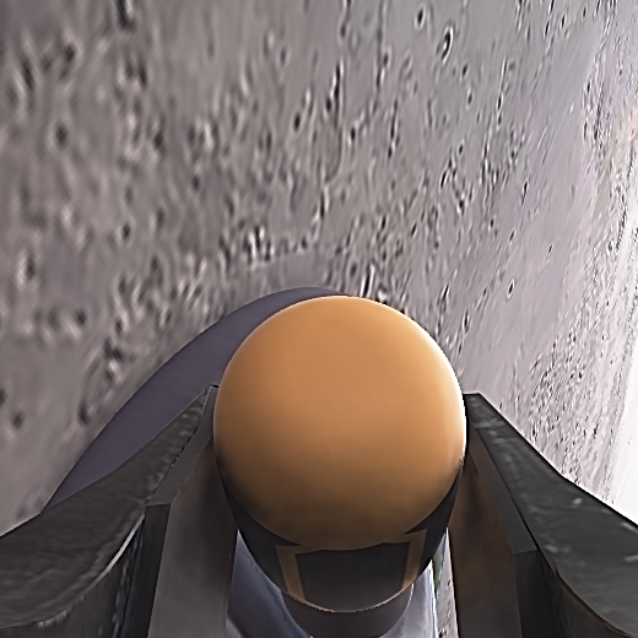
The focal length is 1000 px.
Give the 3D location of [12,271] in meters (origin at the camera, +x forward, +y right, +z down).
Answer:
(0.260, -0.079, -0.012)

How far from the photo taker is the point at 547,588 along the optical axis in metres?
0.085

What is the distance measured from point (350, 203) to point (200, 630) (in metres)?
0.339

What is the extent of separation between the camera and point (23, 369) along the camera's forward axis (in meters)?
0.272

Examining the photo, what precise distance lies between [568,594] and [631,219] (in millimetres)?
1166

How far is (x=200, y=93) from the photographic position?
321mm

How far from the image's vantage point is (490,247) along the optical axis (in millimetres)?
660

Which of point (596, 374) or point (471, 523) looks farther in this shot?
point (596, 374)

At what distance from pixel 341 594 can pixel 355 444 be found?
3.6 centimetres

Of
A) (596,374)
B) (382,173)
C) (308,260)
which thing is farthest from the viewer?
(596,374)

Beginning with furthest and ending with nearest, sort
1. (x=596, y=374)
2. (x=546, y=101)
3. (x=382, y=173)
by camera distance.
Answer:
1. (x=596, y=374)
2. (x=546, y=101)
3. (x=382, y=173)

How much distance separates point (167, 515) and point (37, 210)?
0.611 ft

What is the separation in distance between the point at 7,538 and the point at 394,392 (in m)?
0.041

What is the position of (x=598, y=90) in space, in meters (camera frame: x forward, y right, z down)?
(0.863, 0.241, -0.197)

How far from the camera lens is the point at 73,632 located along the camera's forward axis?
0.241ft

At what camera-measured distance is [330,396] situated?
0.105 meters

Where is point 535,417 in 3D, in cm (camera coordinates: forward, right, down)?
(91.3, 19.8, 9.0)

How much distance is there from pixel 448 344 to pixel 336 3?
277mm

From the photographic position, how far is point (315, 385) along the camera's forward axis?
0.347ft

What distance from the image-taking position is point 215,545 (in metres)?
0.126

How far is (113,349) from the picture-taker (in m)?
0.307

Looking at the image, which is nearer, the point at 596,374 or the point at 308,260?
the point at 308,260
